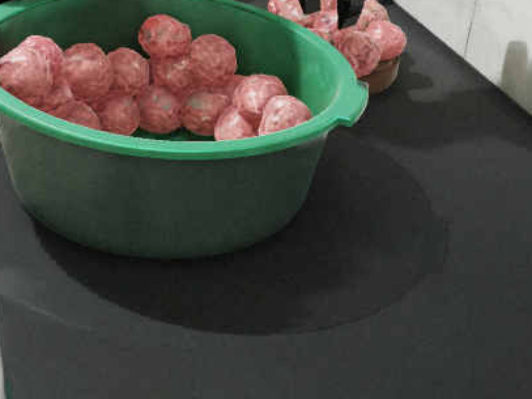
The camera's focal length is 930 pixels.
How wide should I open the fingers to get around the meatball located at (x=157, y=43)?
2.5 inches
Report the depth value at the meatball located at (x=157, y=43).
46.7 inches
